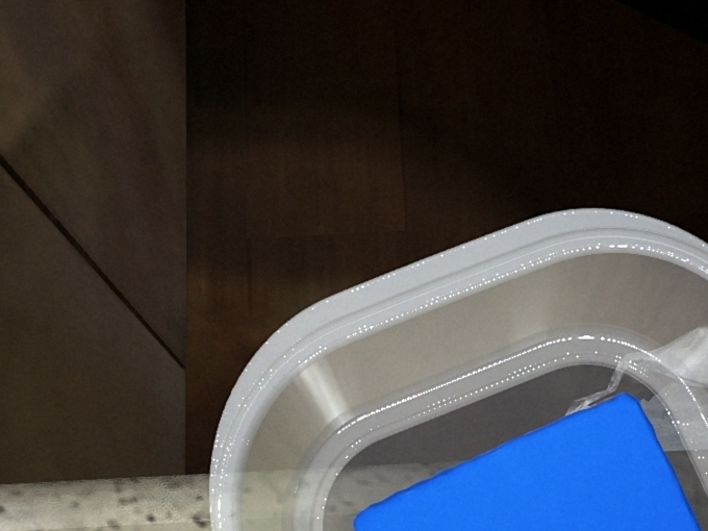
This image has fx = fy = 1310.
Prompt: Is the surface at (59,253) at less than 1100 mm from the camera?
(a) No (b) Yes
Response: b

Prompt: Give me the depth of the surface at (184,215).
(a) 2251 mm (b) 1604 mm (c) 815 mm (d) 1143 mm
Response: d

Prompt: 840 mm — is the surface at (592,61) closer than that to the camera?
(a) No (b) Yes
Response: a

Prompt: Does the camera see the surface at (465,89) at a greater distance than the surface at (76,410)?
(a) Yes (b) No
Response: a

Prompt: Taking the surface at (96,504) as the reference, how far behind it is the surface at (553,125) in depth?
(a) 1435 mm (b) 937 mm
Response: b

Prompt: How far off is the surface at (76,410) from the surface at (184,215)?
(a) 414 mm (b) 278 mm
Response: a

